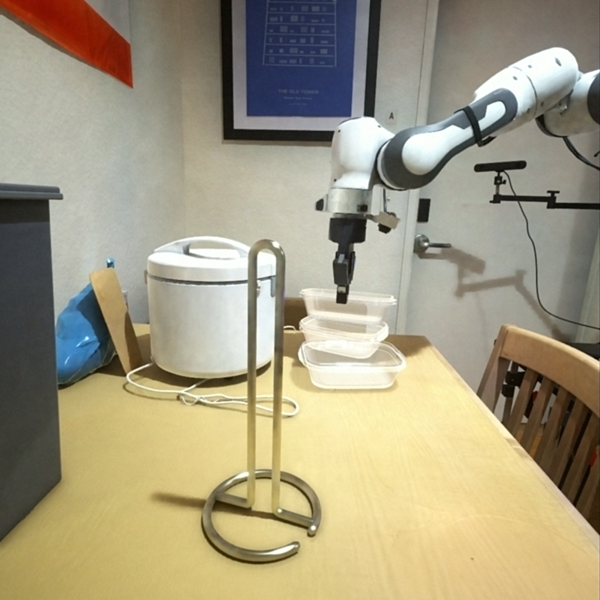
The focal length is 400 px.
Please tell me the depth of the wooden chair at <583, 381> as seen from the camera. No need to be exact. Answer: 69 cm
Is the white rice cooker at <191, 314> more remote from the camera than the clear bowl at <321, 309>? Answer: no
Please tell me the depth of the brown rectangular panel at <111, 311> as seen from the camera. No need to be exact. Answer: 79 cm
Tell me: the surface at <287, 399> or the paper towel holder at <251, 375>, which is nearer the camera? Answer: the paper towel holder at <251, 375>
